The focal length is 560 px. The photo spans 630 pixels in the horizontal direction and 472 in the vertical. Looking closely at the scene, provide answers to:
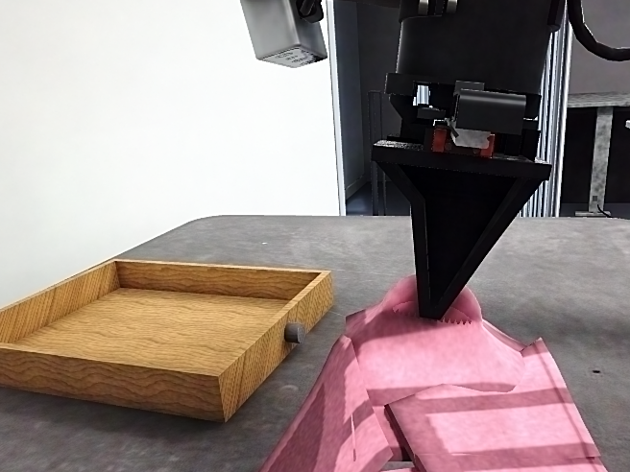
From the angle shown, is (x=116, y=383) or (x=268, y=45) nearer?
(x=268, y=45)

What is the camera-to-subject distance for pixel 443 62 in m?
0.20

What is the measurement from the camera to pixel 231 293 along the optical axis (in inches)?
25.35

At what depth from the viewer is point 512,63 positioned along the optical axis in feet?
0.66

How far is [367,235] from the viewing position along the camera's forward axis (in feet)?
2.86

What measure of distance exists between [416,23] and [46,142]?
66.3 centimetres

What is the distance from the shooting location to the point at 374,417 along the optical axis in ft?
0.71

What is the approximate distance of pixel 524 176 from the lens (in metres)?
0.19

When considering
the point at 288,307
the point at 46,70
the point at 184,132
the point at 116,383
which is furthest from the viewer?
the point at 184,132

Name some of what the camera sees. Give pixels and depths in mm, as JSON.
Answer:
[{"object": "box", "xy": [100, 327], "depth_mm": 586}]

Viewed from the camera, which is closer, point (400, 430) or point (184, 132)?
point (400, 430)

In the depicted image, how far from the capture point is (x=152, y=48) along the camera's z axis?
0.96 meters

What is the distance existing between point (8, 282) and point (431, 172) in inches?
24.85

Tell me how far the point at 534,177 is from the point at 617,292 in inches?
18.43

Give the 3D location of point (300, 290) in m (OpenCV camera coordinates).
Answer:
(-0.016, 0.060, 0.609)

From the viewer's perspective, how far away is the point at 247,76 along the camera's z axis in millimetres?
1292

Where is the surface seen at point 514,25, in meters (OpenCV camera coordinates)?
(0.069, -0.072, 0.197)

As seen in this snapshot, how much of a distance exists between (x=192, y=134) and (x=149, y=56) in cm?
16.6
